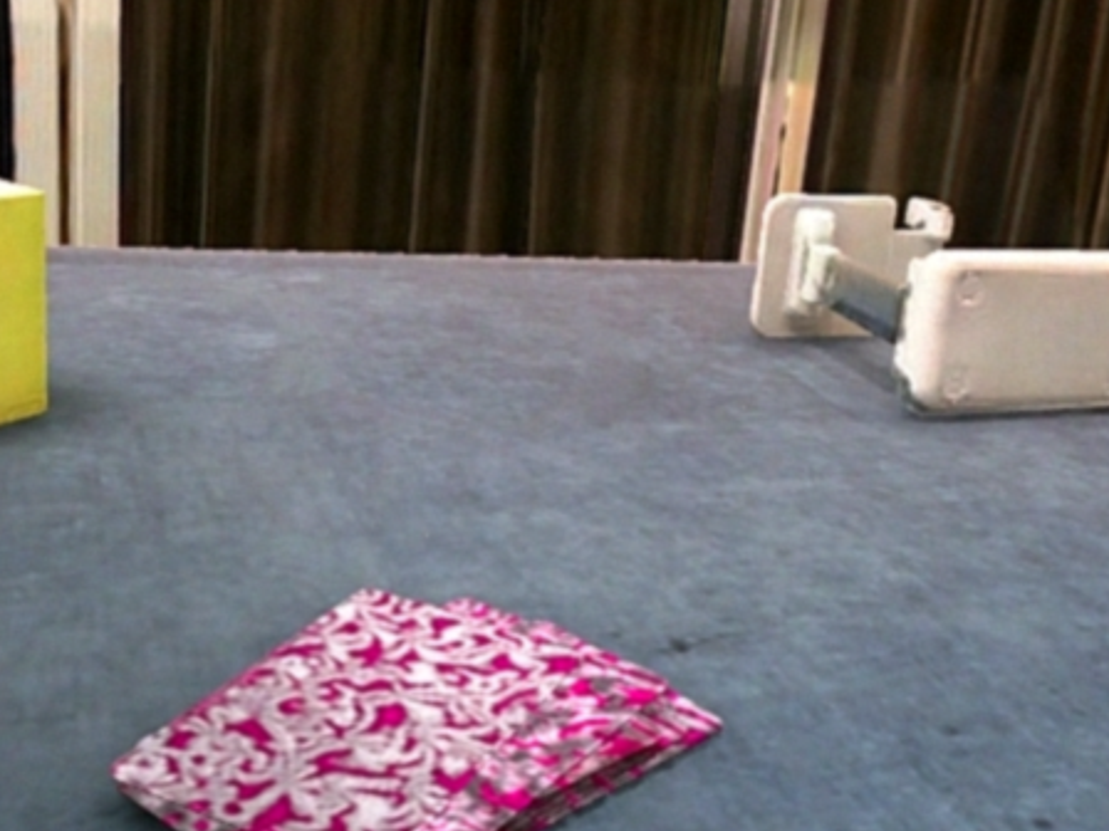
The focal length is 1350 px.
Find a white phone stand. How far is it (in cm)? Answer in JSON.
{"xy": [971, 307], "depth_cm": 49.7}
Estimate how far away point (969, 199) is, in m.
1.11
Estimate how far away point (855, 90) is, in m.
1.10
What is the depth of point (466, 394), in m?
0.48
